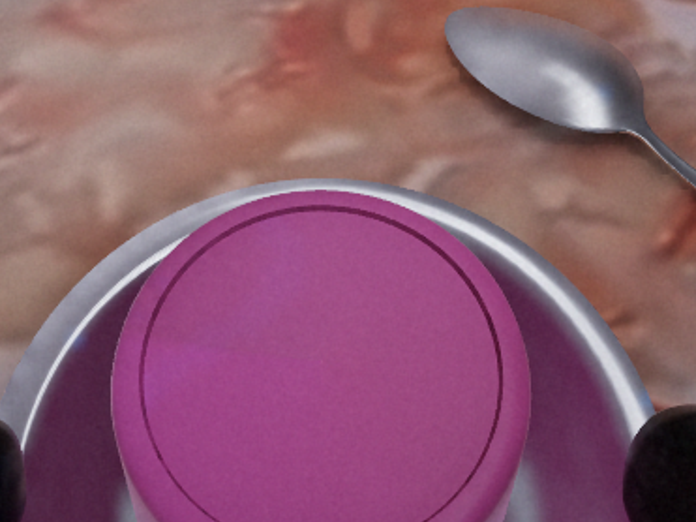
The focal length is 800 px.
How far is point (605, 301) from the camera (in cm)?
21.3
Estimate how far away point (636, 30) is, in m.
0.268
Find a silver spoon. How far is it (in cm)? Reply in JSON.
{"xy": [522, 59], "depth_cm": 24.3}
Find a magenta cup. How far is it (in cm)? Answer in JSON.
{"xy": [376, 389], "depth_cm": 10.2}
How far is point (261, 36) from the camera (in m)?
0.264
